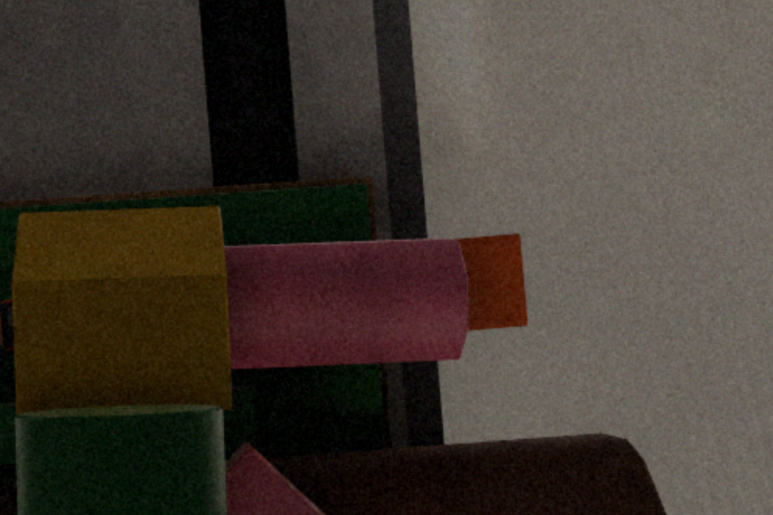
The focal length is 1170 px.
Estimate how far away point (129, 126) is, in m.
0.22
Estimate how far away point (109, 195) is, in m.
0.21
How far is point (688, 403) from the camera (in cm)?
30.3
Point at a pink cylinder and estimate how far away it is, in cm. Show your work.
Location: (422, 296)
Edge pixels: (345, 241), (350, 364)
Size in pixels = √((350 - 345)² + (364 - 241)²) = 123 px
Physical size ≈ 1.6 cm
Depth = focal length · physical size / size in pixels = 1170 · 1.6 / 123 = 15.2 cm
